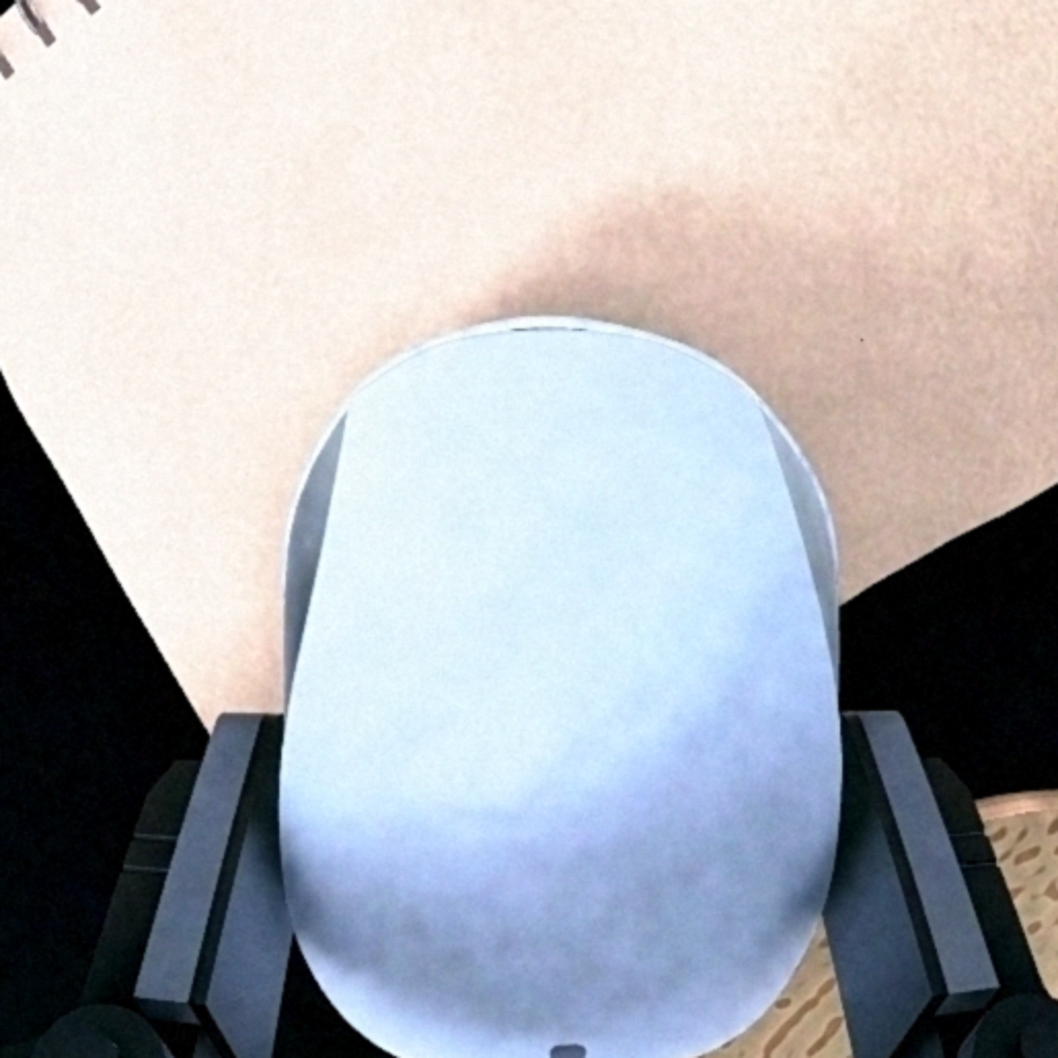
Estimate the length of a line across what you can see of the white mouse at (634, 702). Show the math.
Actual span ≈ 5.0 cm
Edges: (283, 702), (837, 702)
Span in pixels = 837 − 283 = 554 px
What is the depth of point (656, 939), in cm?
8.4
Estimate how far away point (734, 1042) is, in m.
0.182
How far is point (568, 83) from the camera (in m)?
0.121
